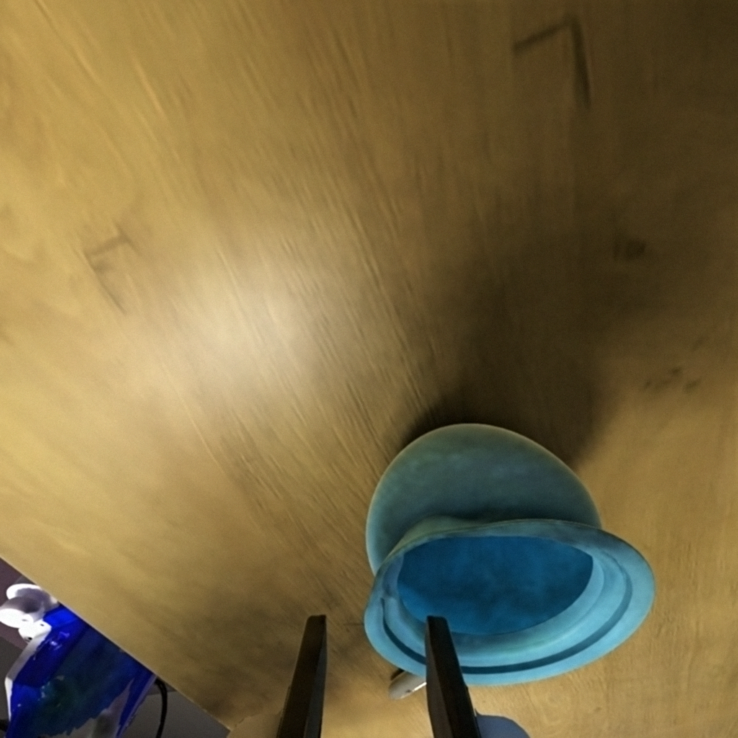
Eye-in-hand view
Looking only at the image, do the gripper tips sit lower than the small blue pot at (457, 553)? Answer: yes
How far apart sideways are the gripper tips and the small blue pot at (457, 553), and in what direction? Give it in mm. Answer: 48 to the right
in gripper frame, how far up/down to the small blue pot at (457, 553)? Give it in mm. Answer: 21 down
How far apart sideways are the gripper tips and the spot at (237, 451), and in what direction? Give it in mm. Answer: 76 to the left
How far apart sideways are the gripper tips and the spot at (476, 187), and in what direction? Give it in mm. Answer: 39 to the right
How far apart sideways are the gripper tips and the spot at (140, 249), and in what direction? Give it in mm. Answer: 97 to the left
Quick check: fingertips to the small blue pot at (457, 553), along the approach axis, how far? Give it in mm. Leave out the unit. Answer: 74
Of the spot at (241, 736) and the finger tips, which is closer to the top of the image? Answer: the finger tips
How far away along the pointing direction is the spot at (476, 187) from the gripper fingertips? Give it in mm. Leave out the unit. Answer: 30
